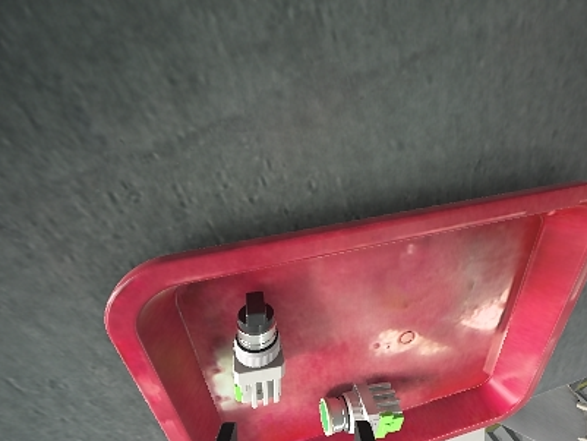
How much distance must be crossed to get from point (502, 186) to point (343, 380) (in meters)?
0.195

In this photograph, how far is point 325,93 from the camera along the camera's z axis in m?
0.134

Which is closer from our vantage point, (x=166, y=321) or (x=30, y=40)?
(x=30, y=40)

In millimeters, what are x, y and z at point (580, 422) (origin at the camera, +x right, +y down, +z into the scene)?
(673, 474, 574)

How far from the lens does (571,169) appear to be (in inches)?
7.19

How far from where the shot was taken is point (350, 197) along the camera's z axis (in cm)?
15.9

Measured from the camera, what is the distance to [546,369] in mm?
291

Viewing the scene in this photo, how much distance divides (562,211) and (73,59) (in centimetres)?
29.1

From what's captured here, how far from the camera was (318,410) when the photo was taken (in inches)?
9.04

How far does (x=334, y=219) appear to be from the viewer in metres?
0.163

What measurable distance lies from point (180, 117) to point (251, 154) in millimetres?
36

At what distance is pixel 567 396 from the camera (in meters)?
0.574

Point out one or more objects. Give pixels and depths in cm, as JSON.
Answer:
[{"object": "white switch", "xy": [252, 325], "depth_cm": 14.6}]

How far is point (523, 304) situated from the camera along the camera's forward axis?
220mm

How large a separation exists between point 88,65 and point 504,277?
297mm

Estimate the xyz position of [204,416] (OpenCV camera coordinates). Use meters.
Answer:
(-0.064, 0.143, 0.187)

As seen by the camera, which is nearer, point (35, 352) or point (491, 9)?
point (491, 9)

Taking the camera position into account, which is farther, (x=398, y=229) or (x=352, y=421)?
(x=352, y=421)
